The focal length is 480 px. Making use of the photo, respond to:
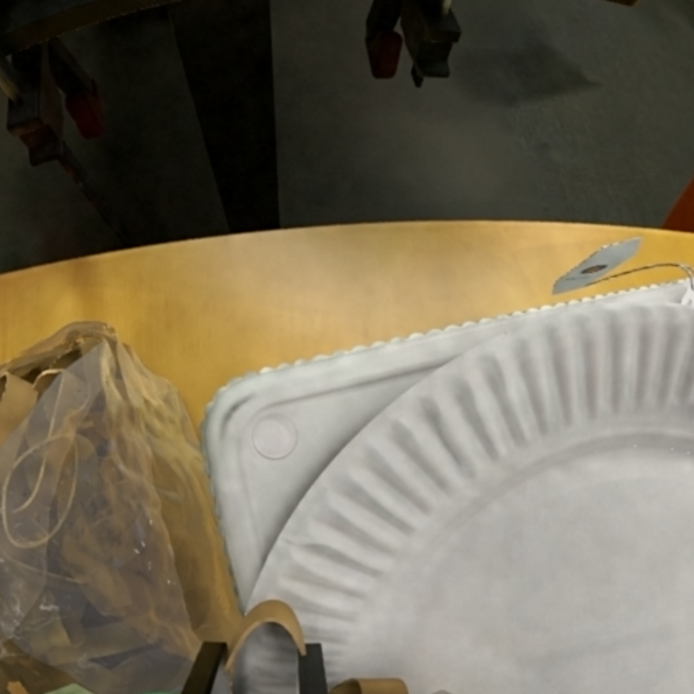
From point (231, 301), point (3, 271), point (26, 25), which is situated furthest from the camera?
point (3, 271)

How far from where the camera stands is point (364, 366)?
133 millimetres

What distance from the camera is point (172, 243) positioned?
30.0 cm

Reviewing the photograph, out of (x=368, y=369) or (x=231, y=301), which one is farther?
(x=231, y=301)

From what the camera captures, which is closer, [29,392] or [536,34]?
[29,392]

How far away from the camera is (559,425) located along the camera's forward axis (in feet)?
0.39

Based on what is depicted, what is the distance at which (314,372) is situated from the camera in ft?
0.43

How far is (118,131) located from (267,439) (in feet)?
4.18

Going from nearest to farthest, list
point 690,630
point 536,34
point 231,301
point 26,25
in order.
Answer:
point 690,630 < point 26,25 < point 231,301 < point 536,34

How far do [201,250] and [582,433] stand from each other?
25.9 cm

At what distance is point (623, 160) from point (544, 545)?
1.55 m

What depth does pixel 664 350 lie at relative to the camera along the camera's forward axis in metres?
0.11

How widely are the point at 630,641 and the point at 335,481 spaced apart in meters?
0.11

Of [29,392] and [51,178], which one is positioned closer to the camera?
[29,392]

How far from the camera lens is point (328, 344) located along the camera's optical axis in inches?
11.81

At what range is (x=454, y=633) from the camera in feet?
0.39

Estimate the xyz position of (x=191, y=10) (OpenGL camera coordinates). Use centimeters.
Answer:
(-10.7, 25.9, -28.7)

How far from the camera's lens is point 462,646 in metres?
0.12

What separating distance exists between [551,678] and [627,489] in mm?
61

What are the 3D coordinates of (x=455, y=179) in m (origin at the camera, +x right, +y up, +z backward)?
(0.284, 0.430, -1.163)

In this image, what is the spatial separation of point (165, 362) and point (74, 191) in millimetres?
1039

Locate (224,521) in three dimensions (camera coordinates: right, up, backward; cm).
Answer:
(-3.4, -4.8, -12.3)

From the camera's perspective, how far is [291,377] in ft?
0.43
